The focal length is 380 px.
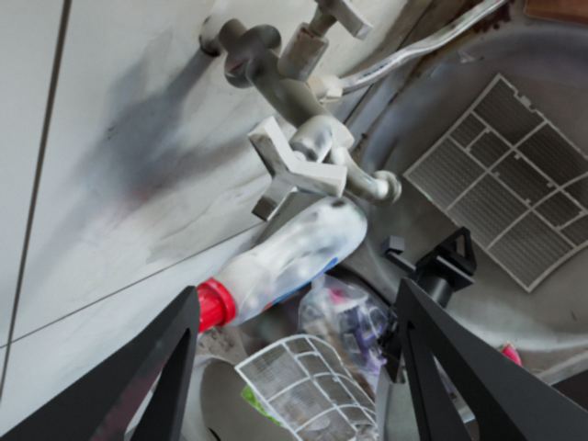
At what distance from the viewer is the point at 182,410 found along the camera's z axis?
12.7 cm

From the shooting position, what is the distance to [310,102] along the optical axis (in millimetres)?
251

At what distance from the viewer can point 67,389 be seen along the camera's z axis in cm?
8.7

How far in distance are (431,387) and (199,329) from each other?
1.275 ft

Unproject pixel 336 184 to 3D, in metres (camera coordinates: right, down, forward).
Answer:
(0.022, -0.018, 0.194)

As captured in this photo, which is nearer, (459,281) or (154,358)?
(154,358)

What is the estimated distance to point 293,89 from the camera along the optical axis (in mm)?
251

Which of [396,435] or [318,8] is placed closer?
[318,8]

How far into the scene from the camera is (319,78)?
0.292m

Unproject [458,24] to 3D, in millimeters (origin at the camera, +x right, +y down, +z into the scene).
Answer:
(163, -193, 379)

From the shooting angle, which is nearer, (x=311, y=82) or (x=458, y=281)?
(x=311, y=82)

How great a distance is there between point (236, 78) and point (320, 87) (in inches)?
2.48

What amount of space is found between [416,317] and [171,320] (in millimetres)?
76

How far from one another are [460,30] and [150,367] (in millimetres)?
415

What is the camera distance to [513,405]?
0.077 m

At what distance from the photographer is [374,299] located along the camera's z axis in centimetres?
69.1

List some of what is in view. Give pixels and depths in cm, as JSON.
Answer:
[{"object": "white filter", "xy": [285, 360], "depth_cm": 74.3}, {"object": "wall tap", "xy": [258, 66], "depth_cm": 25.9}, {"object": "white detergent bottle", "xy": [339, 223], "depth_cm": 60.1}, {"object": "grey hose", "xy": [488, 5], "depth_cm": 38.8}]

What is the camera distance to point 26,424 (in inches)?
3.02
